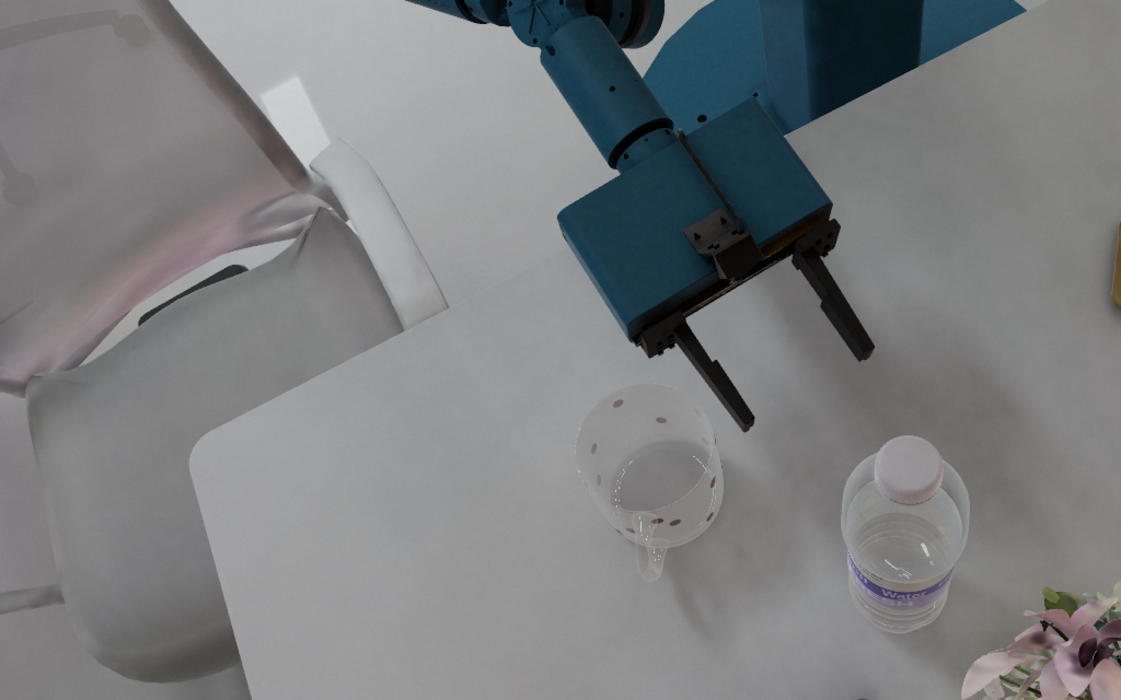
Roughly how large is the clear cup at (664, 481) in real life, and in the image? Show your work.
Real size: about 11.4 cm
Edge pixels: (609, 393), (699, 535)
Size in pixels = sqrt((699 - 609)^2 + (535 - 393)^2) = 168 px
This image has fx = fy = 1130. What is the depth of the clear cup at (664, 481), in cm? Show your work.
Depth = focal length * real size / size in pixels = 1130 * 11.4 / 168 = 76.7 cm
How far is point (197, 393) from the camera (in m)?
1.298
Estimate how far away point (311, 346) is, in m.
1.291
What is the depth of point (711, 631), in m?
0.744
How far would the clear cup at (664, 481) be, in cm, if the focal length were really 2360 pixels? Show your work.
Depth = focal length * real size / size in pixels = 2360 * 11.4 / 168 = 160.1 cm
